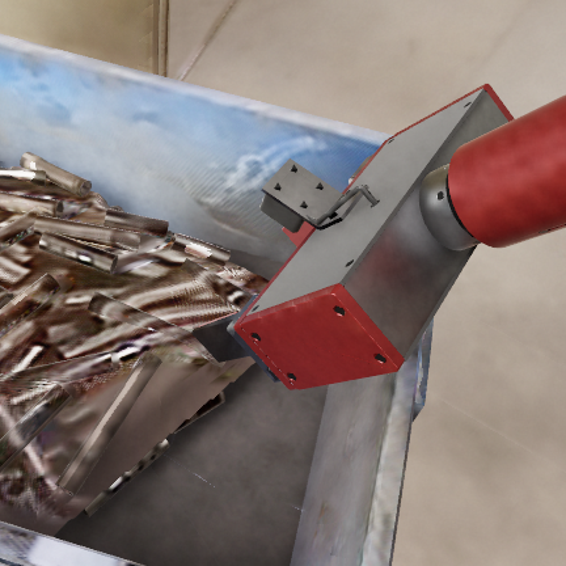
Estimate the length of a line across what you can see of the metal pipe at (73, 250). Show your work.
Actual size ≈ 5.7 cm
Edge pixels: (40, 239), (116, 265)
Apparent size = sqrt((116 - 40)^2 + (265 - 239)^2) = 80 px
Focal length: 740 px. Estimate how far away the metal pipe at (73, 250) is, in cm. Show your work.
Distance from the camera = focal length * actual size / apparent size = 740 * 5.7 / 80 = 52.7 cm
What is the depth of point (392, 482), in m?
0.40
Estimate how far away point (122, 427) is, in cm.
49.1
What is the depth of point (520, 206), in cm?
27.7
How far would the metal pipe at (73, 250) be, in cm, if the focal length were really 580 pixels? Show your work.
Distance from the camera = focal length * actual size / apparent size = 580 * 5.7 / 80 = 41.3 cm
